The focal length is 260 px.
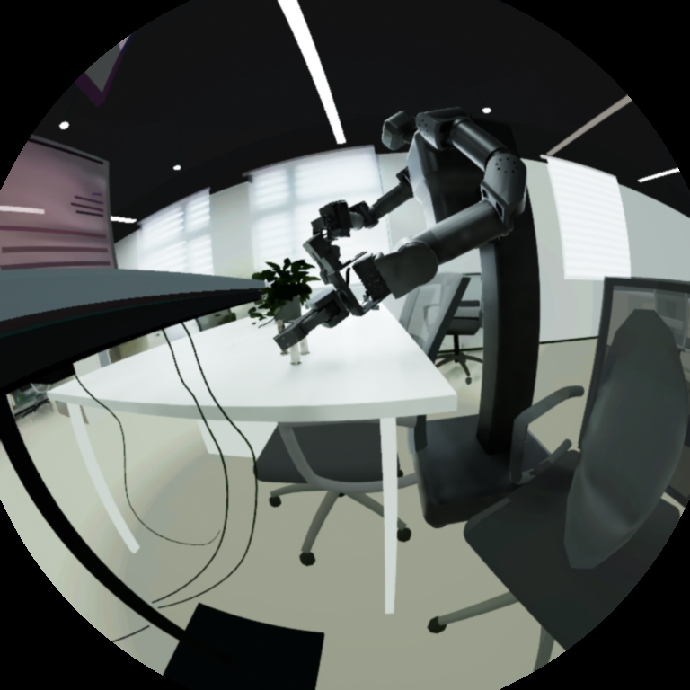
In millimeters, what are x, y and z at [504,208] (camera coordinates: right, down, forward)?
(262, -223, 330)

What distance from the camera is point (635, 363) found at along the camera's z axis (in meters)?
0.200

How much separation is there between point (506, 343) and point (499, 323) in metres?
0.071

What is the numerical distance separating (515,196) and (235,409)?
1.823 feet

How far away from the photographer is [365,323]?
995mm

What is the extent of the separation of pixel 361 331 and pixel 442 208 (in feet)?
1.533

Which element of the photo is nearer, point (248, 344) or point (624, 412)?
point (624, 412)

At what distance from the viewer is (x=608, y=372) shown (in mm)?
258

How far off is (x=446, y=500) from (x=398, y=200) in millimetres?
1165

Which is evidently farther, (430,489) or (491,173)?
(430,489)

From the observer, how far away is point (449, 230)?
1.328 feet

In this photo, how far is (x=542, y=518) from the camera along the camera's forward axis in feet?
1.109

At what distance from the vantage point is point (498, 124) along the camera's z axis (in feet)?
1.859

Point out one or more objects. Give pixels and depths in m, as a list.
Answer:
- potted plant (285, 298): 1.349 m
- stand (311, 635): 0.389 m

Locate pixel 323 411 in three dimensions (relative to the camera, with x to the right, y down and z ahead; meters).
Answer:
(-0.028, 0.087, 0.334)

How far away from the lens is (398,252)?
1.332ft

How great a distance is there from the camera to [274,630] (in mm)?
398

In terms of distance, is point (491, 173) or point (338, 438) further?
point (338, 438)
